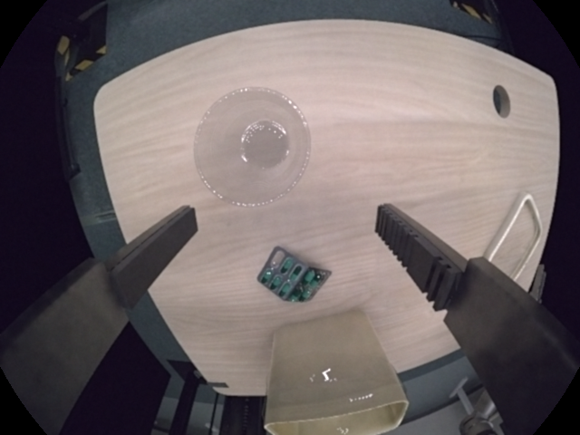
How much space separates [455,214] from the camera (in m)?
0.24

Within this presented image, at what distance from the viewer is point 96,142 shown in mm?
743

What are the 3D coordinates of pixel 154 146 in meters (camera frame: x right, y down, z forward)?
(-0.149, -0.078, 0.207)

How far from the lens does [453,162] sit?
0.720ft

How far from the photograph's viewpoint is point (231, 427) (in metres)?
0.45

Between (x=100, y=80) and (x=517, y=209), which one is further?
(x=100, y=80)

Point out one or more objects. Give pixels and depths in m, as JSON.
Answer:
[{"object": "clear plastic cup", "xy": [272, 159], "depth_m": 0.216}, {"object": "cream square bin", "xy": [309, 388], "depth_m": 0.181}]

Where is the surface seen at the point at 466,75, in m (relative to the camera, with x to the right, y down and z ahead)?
(0.222, -0.179, 0.180)

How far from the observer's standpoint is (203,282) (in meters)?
0.27

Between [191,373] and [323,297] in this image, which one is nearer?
[323,297]

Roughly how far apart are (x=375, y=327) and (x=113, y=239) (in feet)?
3.98

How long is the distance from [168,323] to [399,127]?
1.368ft

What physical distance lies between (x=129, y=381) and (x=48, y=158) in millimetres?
1359

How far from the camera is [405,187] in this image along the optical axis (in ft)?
0.75

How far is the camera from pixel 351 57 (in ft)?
0.60

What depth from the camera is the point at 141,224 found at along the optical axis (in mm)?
237

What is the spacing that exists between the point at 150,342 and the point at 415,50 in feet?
5.99

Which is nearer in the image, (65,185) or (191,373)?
(65,185)
